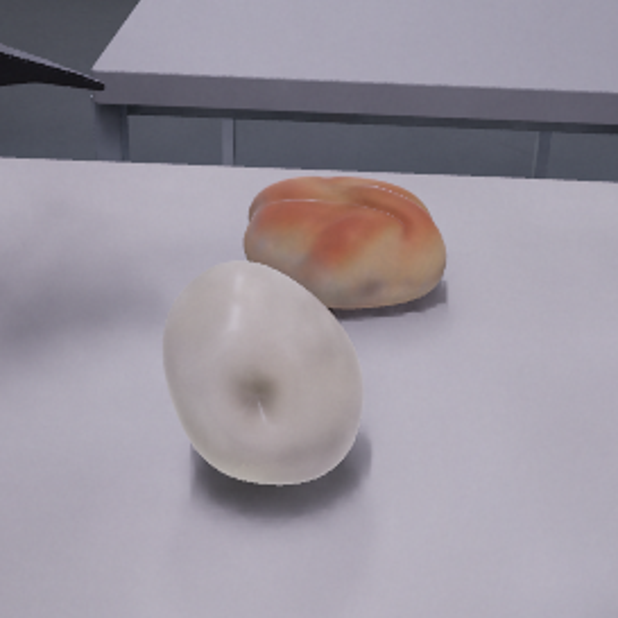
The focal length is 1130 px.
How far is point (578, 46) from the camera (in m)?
0.978
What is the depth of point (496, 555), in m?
0.373
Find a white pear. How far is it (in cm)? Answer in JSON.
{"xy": [236, 349], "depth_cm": 35.1}
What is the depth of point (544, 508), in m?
0.396
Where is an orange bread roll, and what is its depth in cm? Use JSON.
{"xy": [381, 252], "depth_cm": 50.3}
